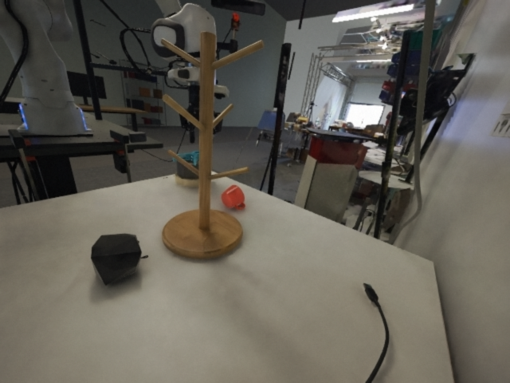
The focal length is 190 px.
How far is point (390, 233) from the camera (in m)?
1.194
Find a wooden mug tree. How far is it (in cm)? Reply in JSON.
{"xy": [205, 224], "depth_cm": 40.1}
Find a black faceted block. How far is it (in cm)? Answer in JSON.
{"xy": [127, 250], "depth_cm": 28.1}
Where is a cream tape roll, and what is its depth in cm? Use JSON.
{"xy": [195, 181], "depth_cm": 62.3}
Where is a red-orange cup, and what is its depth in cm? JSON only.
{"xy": [234, 191], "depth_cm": 51.6}
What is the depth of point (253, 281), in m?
0.318
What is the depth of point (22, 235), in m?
0.347
